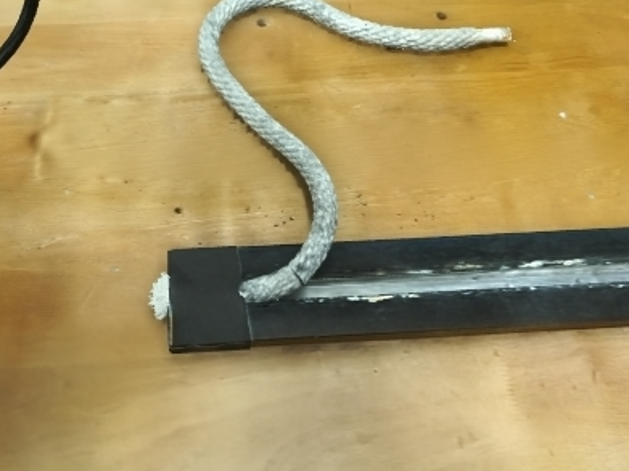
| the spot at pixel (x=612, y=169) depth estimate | 577 millimeters |
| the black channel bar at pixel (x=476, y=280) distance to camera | 513 millimeters |
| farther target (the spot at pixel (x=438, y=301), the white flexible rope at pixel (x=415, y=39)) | the white flexible rope at pixel (x=415, y=39) |
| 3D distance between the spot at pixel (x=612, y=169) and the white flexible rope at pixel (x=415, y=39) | 185 millimeters |
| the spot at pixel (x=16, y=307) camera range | 476 millimeters |
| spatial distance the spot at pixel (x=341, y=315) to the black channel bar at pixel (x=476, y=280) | 103 millimeters |
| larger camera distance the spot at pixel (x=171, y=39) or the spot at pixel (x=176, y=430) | the spot at pixel (x=171, y=39) |
